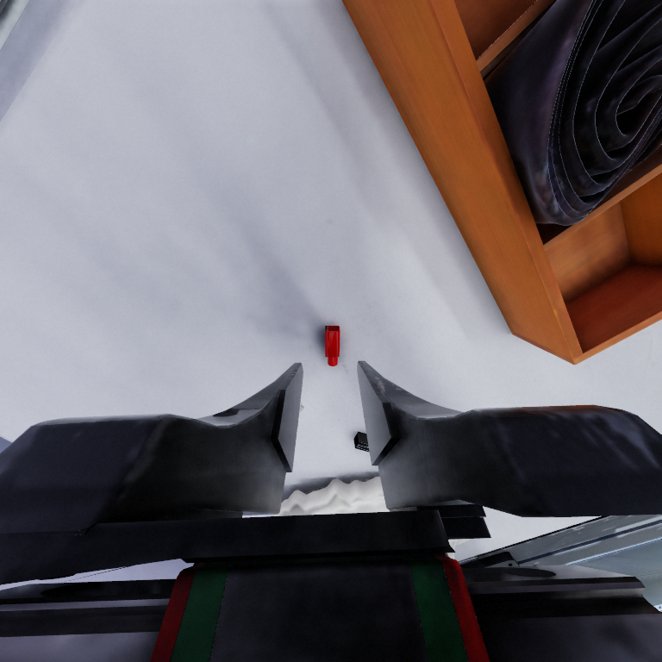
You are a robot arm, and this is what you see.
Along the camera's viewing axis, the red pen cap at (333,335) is 16.0 cm out.
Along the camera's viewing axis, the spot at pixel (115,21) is 10.2 cm out.
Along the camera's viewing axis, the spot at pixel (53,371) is 18.1 cm out.
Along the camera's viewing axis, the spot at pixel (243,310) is 16.3 cm out.
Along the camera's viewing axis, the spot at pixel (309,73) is 11.1 cm out.
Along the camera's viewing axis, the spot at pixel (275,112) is 11.7 cm out.
